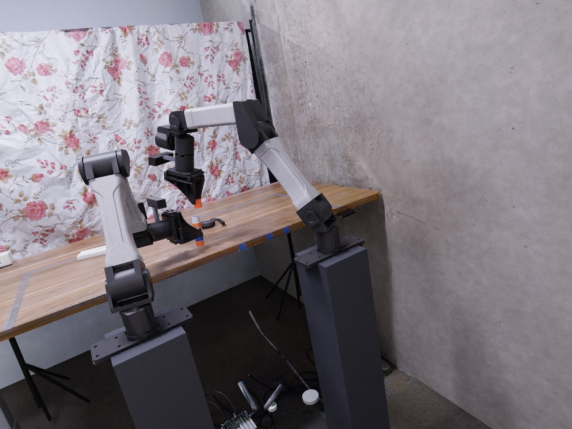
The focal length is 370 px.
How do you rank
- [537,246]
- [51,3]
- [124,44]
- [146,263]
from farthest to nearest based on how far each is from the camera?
[51,3] > [124,44] > [146,263] > [537,246]

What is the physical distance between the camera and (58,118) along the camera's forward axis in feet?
4.82

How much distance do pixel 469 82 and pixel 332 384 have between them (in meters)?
0.95

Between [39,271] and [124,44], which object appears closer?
[39,271]

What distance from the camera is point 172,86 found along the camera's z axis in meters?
1.71

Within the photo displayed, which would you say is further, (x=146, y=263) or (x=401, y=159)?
(x=401, y=159)

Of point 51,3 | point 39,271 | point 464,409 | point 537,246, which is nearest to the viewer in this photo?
point 537,246

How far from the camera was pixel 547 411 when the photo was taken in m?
1.14

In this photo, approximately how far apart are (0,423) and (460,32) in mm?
1884

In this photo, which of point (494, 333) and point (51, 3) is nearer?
point (494, 333)

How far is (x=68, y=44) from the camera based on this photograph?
1452 millimetres

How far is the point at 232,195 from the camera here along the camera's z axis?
192.8 centimetres

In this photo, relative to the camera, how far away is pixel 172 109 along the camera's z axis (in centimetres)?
172.9

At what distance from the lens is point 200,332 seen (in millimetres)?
2339

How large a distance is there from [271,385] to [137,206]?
47.85 inches

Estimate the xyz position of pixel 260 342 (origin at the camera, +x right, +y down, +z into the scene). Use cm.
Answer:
(-15.0, 73.9, 212.3)

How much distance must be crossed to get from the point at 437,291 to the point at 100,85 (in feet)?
5.22

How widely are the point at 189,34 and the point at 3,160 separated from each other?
95.4cm

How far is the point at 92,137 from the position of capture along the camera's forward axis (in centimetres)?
155.9

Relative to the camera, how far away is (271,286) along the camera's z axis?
108.77 inches

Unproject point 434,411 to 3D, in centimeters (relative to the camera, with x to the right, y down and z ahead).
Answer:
(59.5, 78.9, 147.2)

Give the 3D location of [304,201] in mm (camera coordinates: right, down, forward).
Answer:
(47, -32, 949)

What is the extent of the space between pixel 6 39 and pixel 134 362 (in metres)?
1.36
